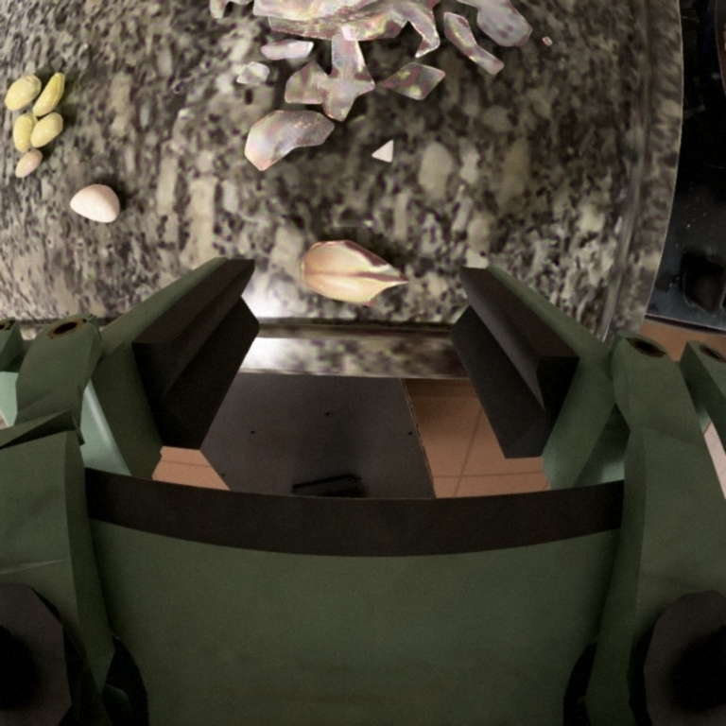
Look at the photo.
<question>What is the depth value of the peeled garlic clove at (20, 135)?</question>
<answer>81 mm</answer>
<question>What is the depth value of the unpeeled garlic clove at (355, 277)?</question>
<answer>118 mm</answer>
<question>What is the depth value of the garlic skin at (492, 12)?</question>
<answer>79 mm</answer>
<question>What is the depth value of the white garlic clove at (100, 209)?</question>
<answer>105 mm</answer>
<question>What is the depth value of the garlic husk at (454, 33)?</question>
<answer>85 mm</answer>
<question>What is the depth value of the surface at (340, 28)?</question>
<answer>86 mm</answer>
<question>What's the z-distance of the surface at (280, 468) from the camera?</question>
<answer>862 mm</answer>
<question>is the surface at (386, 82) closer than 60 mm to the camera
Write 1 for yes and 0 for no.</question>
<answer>0</answer>
